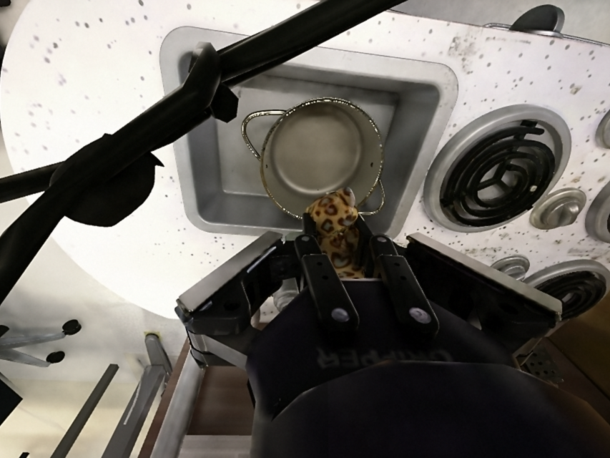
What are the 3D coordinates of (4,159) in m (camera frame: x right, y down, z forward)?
(-1.022, -0.236, 0.723)

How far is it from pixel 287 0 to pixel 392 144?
0.565 ft

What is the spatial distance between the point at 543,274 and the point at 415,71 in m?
0.336

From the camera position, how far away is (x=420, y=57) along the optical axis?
0.625 feet

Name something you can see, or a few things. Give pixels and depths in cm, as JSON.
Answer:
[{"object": "pot", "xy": [297, 174], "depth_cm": 30.4}]

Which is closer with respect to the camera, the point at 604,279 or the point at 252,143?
the point at 252,143

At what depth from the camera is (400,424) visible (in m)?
0.033

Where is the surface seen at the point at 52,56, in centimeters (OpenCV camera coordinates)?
(-20.1, -13.7, 17.1)

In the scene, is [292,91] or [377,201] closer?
[292,91]

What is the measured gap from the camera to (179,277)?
0.303m

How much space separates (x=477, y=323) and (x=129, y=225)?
12.63 inches

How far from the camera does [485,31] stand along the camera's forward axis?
0.185 meters

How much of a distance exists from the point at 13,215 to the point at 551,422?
4.673 feet

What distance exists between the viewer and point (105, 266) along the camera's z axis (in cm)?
28.6

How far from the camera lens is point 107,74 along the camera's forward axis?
180 mm

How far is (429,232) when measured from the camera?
28.7 cm

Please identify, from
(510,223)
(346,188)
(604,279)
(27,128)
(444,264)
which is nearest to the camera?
(444,264)

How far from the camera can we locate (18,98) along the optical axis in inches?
7.23
